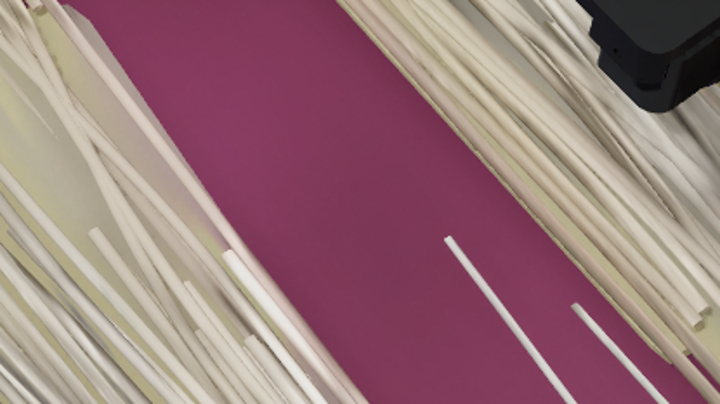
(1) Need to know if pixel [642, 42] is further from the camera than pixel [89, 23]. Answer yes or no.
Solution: No
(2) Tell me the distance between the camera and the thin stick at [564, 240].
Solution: I'd say 112.6 cm.
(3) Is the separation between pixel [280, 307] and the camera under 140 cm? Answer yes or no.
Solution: Yes
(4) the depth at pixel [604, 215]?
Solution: About 112.9 cm from the camera.
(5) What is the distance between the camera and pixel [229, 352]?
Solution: Close to 112.2 cm.
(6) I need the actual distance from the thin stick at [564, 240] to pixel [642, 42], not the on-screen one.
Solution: roughly 14.3 cm
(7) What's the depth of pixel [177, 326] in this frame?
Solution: Somewhere near 112.5 cm.
